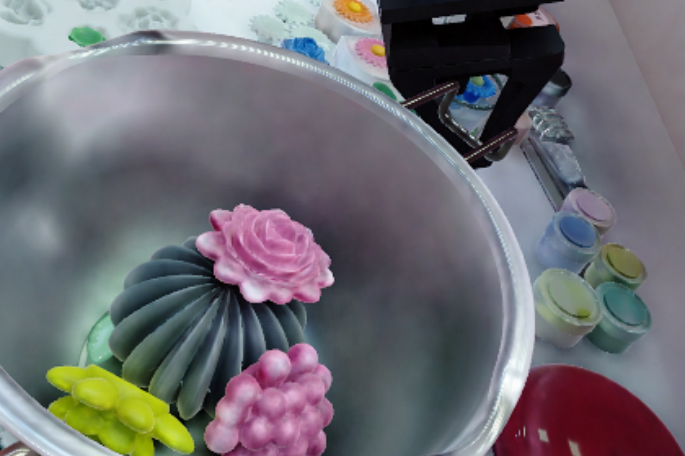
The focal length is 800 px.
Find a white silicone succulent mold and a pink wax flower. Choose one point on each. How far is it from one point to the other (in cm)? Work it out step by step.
White silicone succulent mold: pixel (12, 0), depth ≈ 39.7 cm
Pink wax flower: pixel (289, 254), depth ≈ 21.0 cm
Offset in the image plane ≈ 18.9 cm
Depth offset = 39.7 − 21.0 = 18.7 cm
Straight-line distance = √(offset in the image plane² + depth offset²) = √(18.9² + 18.7²) = 26.6 cm
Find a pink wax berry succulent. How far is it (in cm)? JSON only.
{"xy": [248, 432], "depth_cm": 19.0}
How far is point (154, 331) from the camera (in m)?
0.202
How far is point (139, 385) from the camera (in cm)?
21.0
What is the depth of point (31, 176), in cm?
20.9
